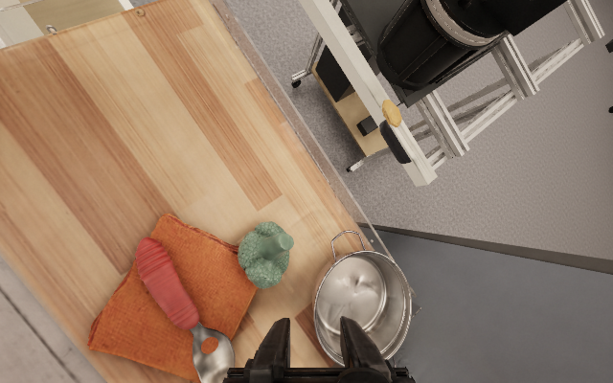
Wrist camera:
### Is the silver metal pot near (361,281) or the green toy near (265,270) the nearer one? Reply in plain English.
The green toy.

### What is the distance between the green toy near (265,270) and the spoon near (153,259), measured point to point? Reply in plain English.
They're about 89mm apart.

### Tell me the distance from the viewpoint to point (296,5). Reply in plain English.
The camera is 886mm from point (296,5).

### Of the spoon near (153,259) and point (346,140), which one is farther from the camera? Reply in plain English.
That's point (346,140).

